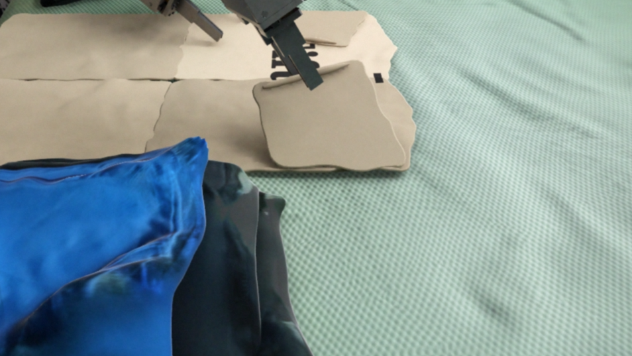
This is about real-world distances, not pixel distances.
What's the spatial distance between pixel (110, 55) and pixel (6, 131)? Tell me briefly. Somewhere around 209 mm.
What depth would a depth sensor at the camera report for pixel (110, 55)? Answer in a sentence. I'd estimate 828 mm.
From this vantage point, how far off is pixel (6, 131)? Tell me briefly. 665 mm or so.
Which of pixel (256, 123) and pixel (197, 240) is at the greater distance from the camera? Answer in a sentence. I'd go with pixel (256, 123).
